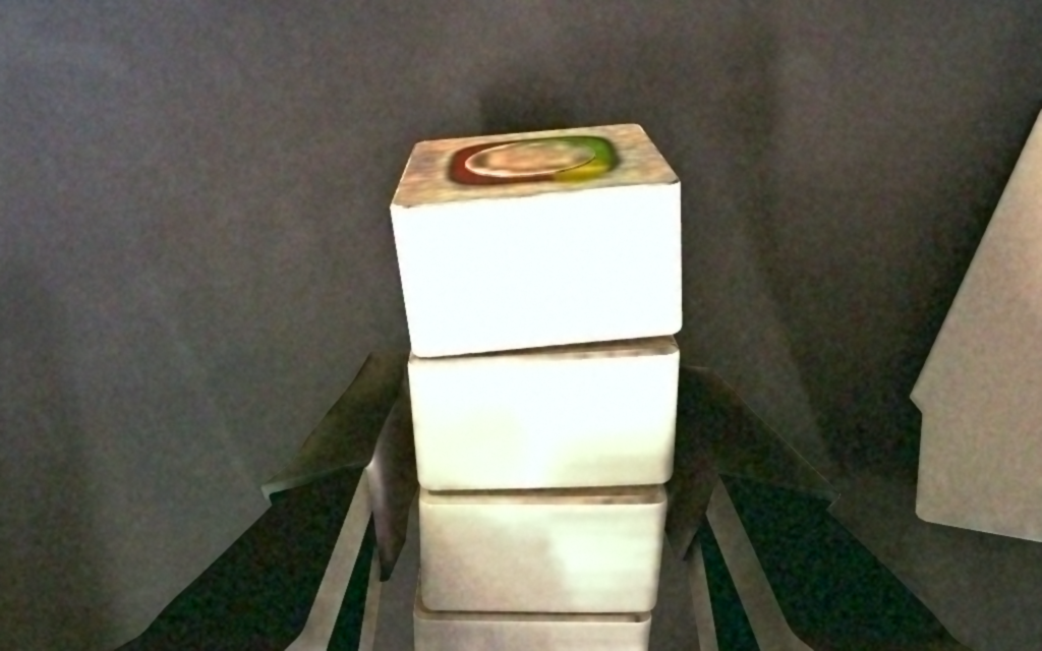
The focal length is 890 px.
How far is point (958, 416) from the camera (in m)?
0.164
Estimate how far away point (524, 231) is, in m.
0.112
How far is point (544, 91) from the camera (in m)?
0.160
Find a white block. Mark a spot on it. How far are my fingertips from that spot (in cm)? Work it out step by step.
Where the fingertips would meet: pixel (539, 374), depth ≈ 15.0 cm
White block: pixel (558, 275), depth ≈ 11.4 cm
Forward = object depth − fingertip depth = 11.4 − 15.0 = -3.6 cm
Right of the fingertips ≈ 0.2 cm
Down from the fingertips ≈ -1.5 cm
Straight-line distance = √(forward² + right² + down²) = √((-3.6)² + 0.2² + (-1.5)²) = 3.9 cm
